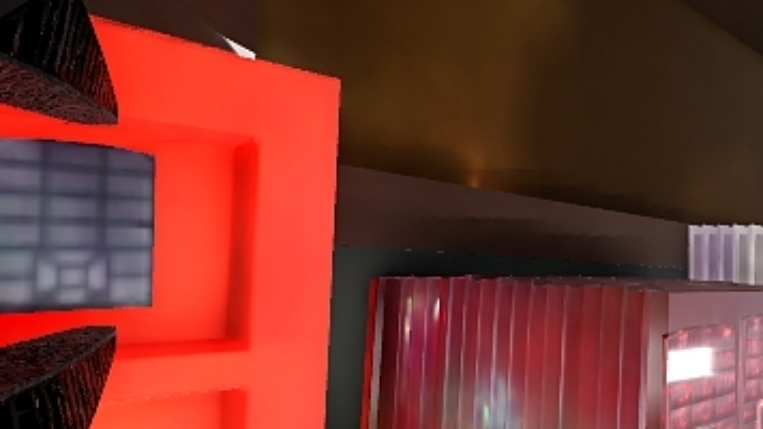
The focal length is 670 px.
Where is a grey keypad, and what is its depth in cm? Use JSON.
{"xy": [54, 194], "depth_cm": 19.8}
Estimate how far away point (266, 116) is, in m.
0.23
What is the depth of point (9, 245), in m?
0.19
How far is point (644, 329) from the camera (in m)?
0.21
